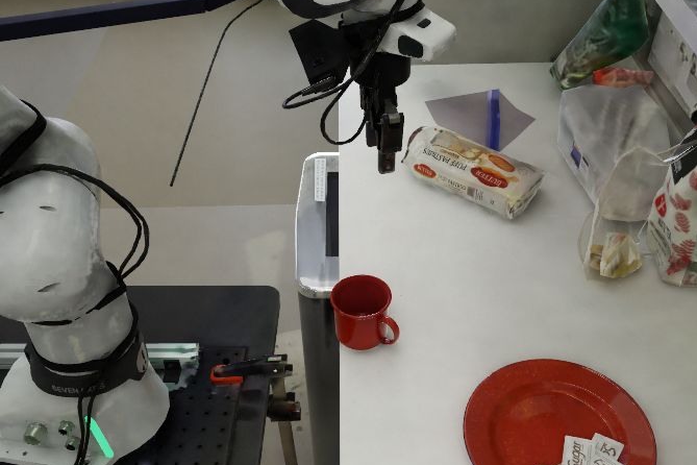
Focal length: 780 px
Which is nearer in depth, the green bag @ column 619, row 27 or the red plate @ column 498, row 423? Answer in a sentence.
The red plate sits closer.
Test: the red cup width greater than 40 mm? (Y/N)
Y
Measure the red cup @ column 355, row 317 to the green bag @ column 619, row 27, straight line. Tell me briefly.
roughly 875 mm
